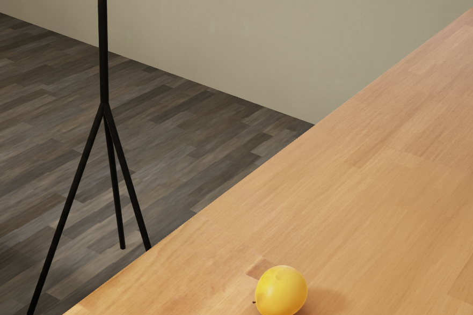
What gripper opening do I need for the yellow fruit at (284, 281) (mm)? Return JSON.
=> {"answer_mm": 82}
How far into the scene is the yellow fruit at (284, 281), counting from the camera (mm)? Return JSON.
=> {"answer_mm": 1063}
